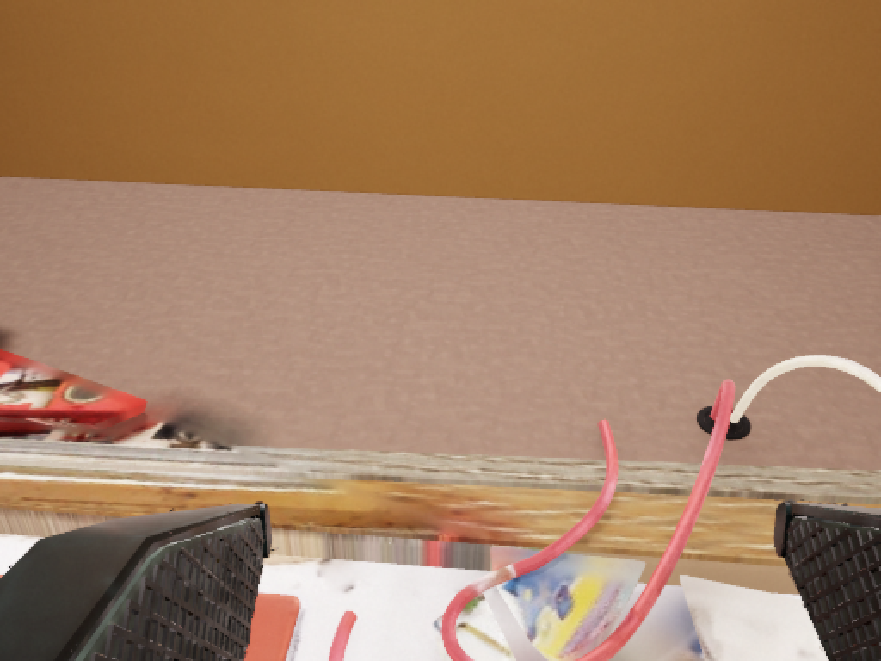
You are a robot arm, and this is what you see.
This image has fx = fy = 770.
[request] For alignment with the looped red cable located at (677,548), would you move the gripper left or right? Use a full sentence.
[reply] The looped red cable located at (677,548) lies to the gripper's right.
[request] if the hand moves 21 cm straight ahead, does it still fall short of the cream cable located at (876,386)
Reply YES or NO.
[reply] NO
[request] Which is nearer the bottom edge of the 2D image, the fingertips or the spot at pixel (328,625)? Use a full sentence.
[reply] The spot at pixel (328,625) is nearer the bottom of the 2D image than the fingertips.
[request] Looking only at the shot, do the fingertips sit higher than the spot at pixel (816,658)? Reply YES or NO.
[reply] YES.
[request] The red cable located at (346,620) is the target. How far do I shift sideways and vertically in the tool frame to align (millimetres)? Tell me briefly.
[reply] It's 41 mm left and 133 mm down.
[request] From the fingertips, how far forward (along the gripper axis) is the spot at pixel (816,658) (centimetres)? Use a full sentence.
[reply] The gripper's remaining advance to be level with the spot at pixel (816,658) is 16.0 cm.
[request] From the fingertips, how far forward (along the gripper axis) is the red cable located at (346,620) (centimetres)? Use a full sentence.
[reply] Projected onto the approach axis, the distance from the fingertips to the red cable located at (346,620) comes to 17.5 cm.
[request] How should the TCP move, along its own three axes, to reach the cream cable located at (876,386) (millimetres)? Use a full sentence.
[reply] It's 127 mm right, 37 mm down and 154 mm forward in the gripper's frame.
